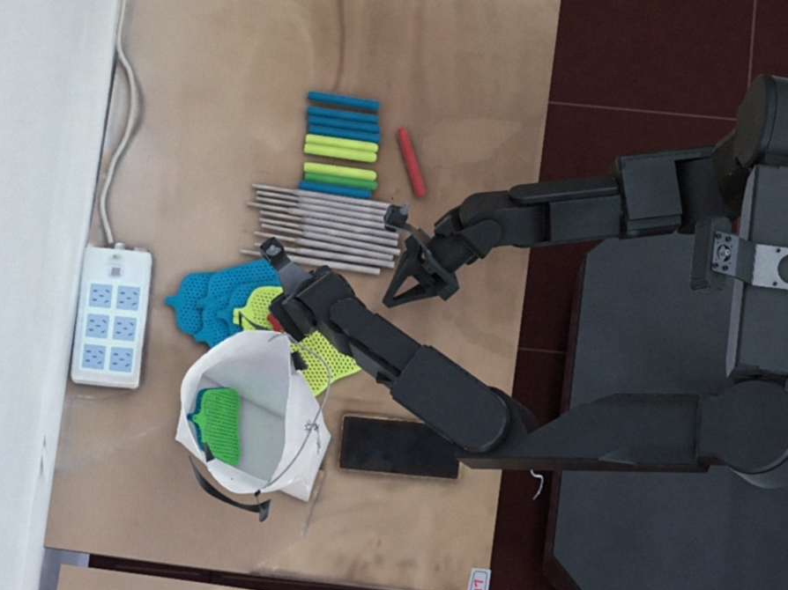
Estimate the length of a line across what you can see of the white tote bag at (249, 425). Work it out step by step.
Physical size ≈ 22.1 cm
Opposite edges: (227, 489), (283, 332)
Size in pixels = √((283 - 227)² + (489 - 332)²) = 167 px
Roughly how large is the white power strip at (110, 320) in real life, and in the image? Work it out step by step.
Physical size ≈ 20.7 cm
Opposite edges: (104, 385), (118, 243)
Size in pixels = √((118 - 104)² + (385 - 243)²) = 143 px
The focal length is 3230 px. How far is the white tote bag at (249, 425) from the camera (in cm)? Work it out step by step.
Distance = focal length × physical size / size in pixels = 3230 × 22.1 / 167 = 427.4 cm
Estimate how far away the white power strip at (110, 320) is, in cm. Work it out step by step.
Distance = focal length × physical size / size in pixels = 3230 × 20.7 / 143 = 467.6 cm
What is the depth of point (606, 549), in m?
4.999
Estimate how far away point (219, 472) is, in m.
4.339
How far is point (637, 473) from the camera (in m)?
5.019
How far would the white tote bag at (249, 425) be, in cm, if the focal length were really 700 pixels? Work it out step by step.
Distance = focal length × physical size / size in pixels = 700 × 22.1 / 167 = 92.6 cm
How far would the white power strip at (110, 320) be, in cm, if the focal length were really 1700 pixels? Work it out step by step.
Distance = focal length × physical size / size in pixels = 1700 × 20.7 / 143 = 246.1 cm
